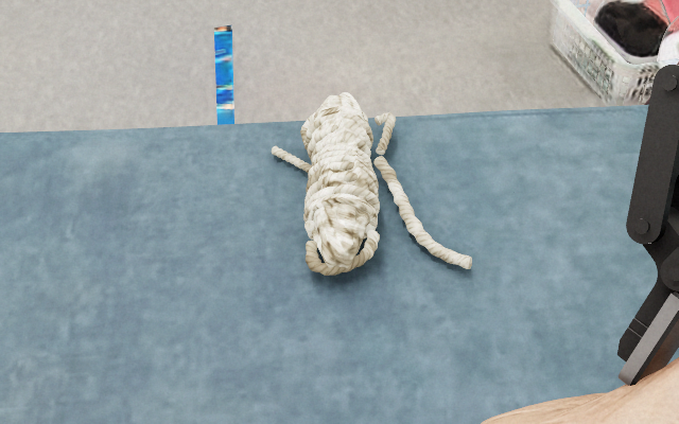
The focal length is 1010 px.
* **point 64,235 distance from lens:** 25.2 inches
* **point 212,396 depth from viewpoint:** 21.7 inches
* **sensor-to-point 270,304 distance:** 23.8 inches
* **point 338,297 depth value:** 24.0 inches
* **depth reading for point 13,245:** 24.9 inches
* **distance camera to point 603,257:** 25.3 inches
